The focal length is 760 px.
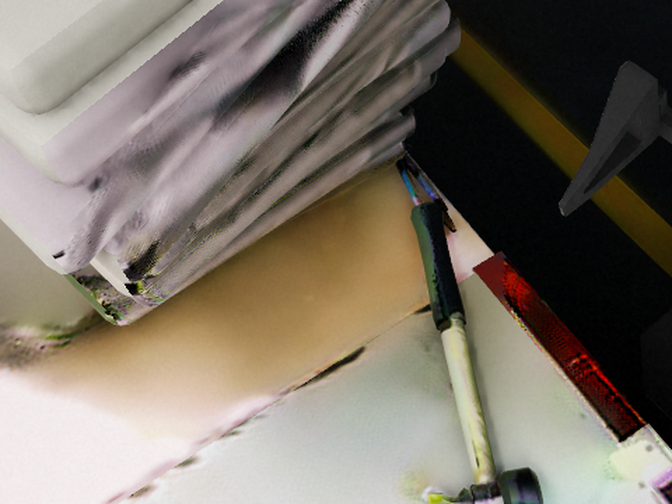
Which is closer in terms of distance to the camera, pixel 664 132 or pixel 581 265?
pixel 664 132

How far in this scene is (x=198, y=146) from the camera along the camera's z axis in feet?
1.403

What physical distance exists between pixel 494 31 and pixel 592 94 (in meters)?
0.277

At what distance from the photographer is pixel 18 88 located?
1.102 ft

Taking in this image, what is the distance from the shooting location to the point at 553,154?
1524mm

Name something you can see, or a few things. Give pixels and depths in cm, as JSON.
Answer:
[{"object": "hammer", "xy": [483, 464], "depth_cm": 53.6}]

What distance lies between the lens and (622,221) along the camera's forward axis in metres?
1.427

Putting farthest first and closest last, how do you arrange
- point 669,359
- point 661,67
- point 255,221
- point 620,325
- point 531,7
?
point 531,7 → point 661,67 → point 620,325 → point 669,359 → point 255,221

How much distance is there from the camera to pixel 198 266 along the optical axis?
0.550 meters

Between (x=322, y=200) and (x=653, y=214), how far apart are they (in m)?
0.957

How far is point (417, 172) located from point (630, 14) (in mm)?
1253

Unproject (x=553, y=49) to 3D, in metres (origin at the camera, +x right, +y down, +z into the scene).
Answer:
(0.484, -0.450, 1.670)

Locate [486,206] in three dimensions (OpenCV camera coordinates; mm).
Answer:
(295, -89, 1477)

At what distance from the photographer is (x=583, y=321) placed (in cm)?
133.2

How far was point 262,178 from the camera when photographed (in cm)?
55.1

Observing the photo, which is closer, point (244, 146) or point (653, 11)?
point (244, 146)

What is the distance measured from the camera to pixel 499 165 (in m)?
1.524

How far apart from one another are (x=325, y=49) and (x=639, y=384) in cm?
77.2
